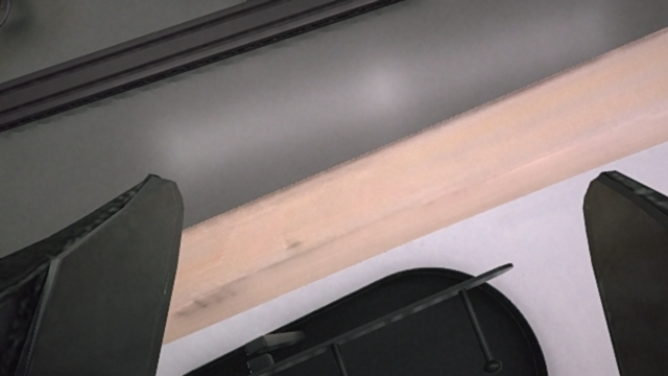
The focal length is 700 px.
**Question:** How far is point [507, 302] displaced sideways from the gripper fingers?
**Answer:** Right 10.7 cm.

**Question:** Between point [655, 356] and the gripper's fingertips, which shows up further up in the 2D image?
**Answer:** The gripper's fingertips.

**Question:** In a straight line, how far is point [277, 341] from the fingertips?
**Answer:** About 23.9 cm.

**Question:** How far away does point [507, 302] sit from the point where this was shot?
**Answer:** About 47.3 cm.

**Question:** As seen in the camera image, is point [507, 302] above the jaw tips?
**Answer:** No.

